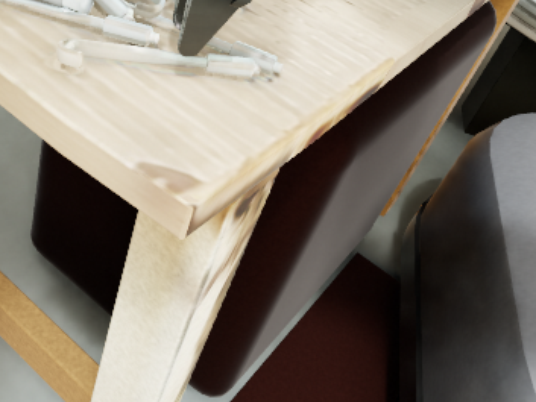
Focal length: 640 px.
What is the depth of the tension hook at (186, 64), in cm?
26.0
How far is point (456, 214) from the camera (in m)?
0.685
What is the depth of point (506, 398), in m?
0.476
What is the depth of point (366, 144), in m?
0.458
